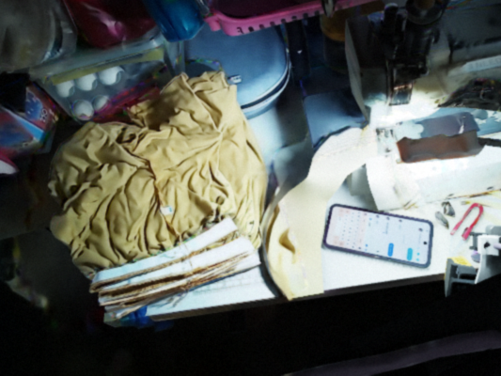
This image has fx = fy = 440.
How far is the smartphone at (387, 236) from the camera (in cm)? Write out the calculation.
Actual size ≈ 16.3 cm
Edges: (326, 223), (432, 246)
Size in pixels = √((432 - 326)² + (246 - 223)²) = 108 px
Distance = focal length × actual size / size in pixels = 440 × 16.3 / 108 = 66.4 cm
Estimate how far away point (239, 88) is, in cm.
80.9
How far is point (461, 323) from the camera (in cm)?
22.4
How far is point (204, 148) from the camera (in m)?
0.801
